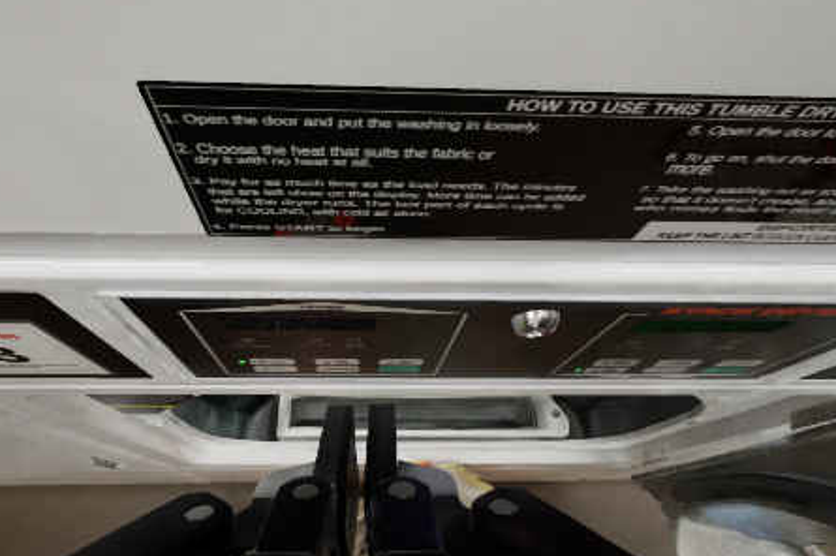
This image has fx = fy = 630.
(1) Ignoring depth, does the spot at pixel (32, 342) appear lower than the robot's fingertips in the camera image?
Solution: no
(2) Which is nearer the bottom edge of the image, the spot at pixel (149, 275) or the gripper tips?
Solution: the gripper tips
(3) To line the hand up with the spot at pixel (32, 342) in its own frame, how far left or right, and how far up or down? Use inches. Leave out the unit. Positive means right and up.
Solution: (-6.3, -0.8)
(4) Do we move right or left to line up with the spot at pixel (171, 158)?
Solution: left
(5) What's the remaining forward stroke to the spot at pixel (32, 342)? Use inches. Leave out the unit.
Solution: 5.0
